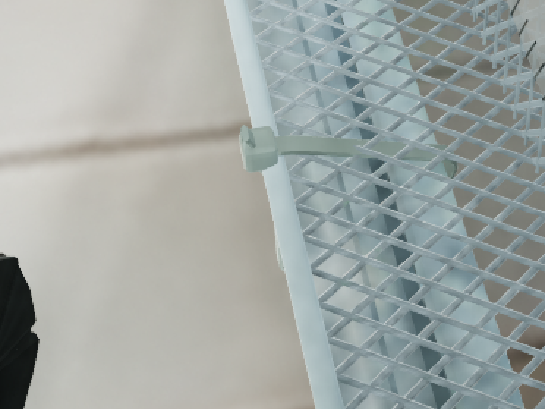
Camera-to-spot at (195, 169) range? A rough figure will do. -> 0.18 m
Camera-to-spot at (299, 91) range? A rough figure will do. -> 0.15 m
Camera-to-spot at (261, 342) range? A rough figure will do. -> 0.16 m
Camera-to-spot at (388, 144) range? A rough figure will do. -> 0.13 m
Camera-to-spot at (538, 345) range? A rough figure will do. -> 0.16 m
